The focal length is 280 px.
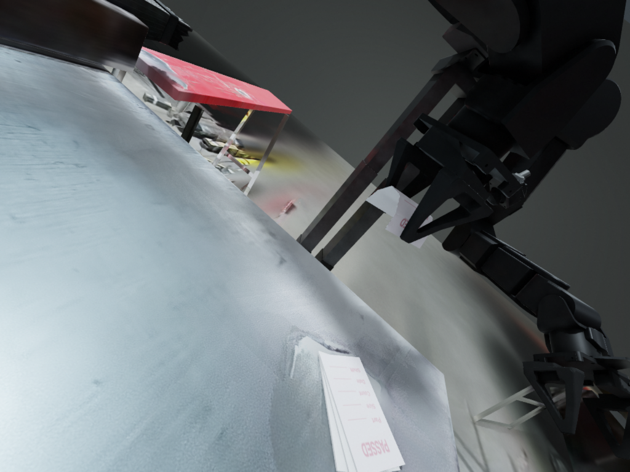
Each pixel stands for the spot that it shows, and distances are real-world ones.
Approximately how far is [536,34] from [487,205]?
0.403 ft

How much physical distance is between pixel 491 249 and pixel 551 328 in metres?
0.216

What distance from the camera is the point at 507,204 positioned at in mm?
304

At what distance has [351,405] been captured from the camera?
0.794 feet

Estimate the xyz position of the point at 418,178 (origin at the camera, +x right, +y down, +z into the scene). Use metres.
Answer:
(0.118, -0.066, 0.317)

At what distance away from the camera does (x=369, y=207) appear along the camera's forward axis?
2.777ft

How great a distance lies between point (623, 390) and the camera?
1.240 feet

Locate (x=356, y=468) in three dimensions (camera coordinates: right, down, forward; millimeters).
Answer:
(30, 168, 201)

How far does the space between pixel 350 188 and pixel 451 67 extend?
0.380 metres

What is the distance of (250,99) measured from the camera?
1.083 metres

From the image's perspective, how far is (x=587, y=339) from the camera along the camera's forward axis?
409 millimetres

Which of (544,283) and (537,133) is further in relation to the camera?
(544,283)

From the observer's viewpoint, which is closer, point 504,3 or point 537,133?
point 504,3

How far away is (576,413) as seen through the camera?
1.153ft

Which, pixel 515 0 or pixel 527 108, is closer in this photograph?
pixel 515 0

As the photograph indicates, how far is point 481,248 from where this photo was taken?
2.102 feet

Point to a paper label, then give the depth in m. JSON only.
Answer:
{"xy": [402, 205], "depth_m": 0.268}

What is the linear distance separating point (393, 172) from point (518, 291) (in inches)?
17.27
